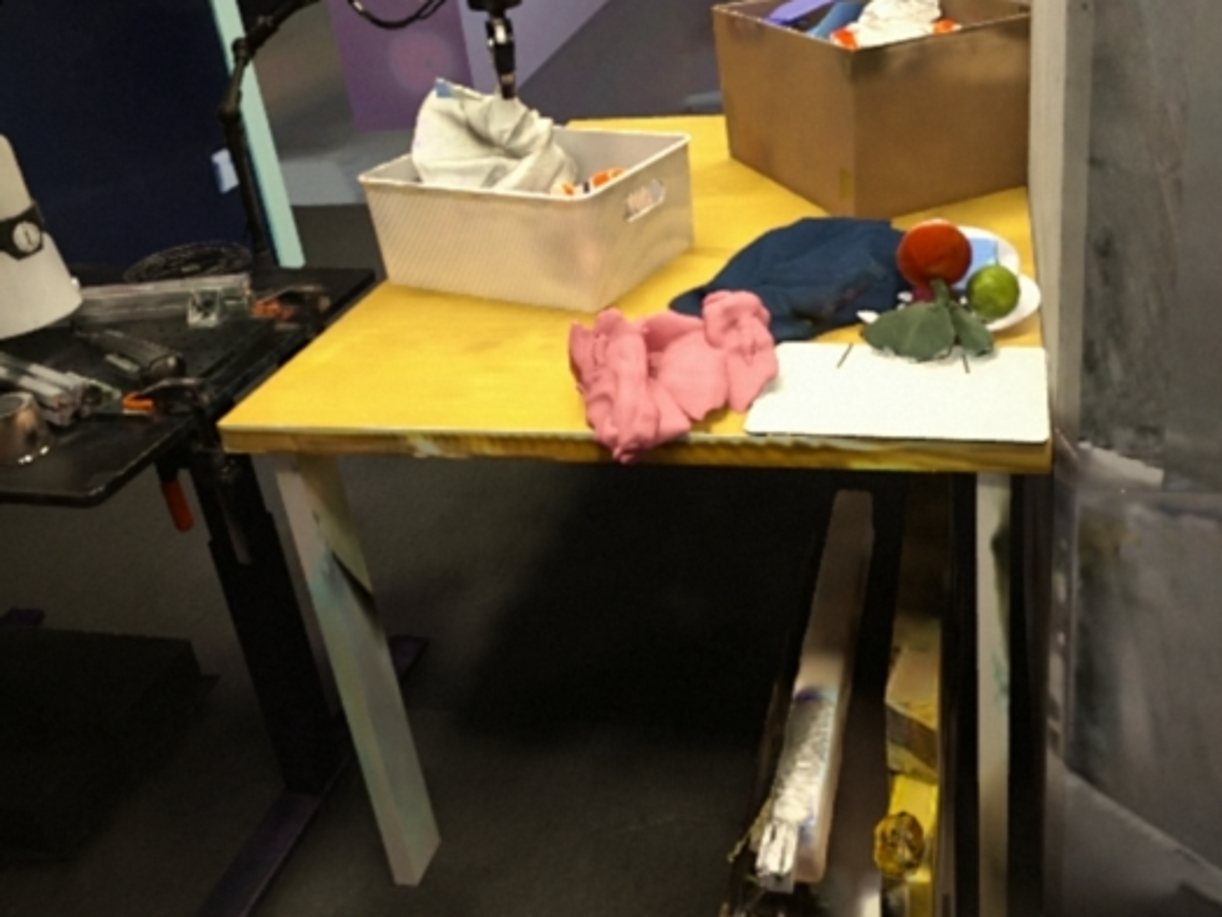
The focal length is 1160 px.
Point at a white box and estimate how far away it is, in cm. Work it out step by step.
Position in the image: (448, 250)
Opposite edges: (373, 219), (692, 219)
Span in the image = 692 - 373 = 319 px
Physical span ~ 44.1 cm
Distance from the camera = focal length * physical span / span in the image = 1160 * 44.1 / 319 = 160.4 cm
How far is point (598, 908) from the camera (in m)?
1.538
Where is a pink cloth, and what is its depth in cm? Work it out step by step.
Position in the image: (656, 381)
Opposite edges: (583, 398), (771, 340)
Span in the image = sqrt((771 - 583)**2 + (398 - 340)**2) = 197 px
Physical span ~ 21.3 cm
Distance from the camera = focal length * physical span / span in the image = 1160 * 21.3 / 197 = 125.4 cm
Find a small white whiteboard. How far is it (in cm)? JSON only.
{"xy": [782, 404], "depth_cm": 122.3}
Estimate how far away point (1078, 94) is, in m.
0.997
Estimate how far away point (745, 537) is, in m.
2.274
